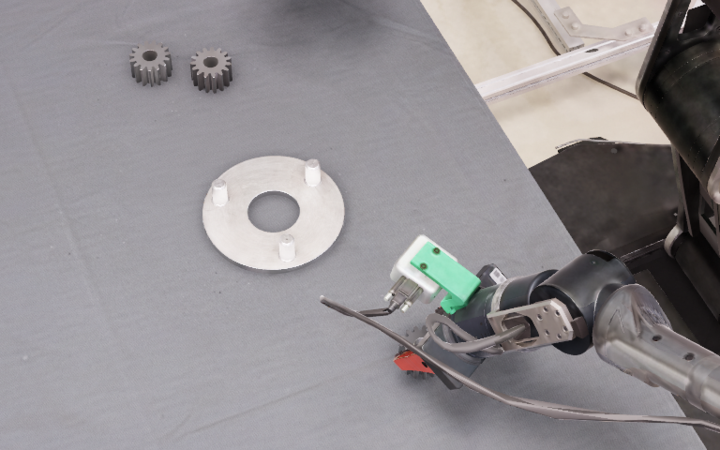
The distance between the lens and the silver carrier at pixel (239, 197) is 158 centimetres.
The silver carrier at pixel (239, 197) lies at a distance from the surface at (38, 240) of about 20 centimetres.
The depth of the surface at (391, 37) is 172 centimetres.
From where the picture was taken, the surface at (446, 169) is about 161 centimetres away.
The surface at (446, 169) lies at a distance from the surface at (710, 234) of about 64 centimetres.
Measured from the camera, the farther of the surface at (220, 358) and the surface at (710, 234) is the surface at (710, 234).
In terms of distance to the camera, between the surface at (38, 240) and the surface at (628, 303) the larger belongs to the surface at (38, 240).
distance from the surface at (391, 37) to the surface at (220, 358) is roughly 43 centimetres
